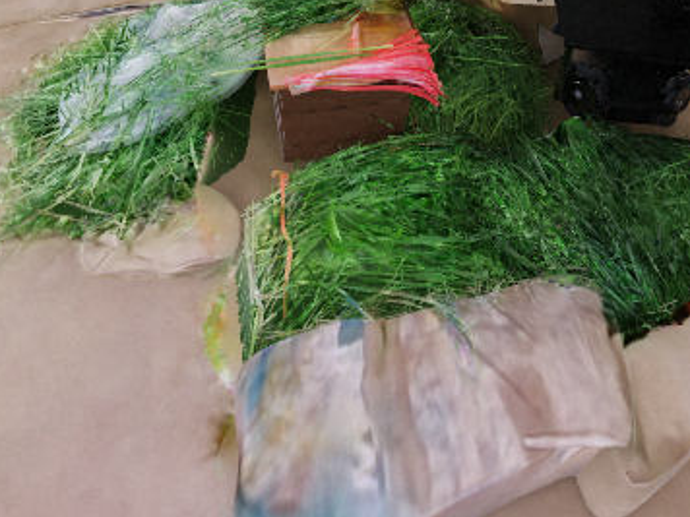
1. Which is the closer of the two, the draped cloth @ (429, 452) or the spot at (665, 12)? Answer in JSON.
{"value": "draped cloth @ (429, 452)"}
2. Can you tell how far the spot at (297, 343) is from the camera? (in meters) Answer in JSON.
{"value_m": 1.38}
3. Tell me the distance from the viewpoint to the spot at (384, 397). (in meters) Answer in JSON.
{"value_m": 1.27}
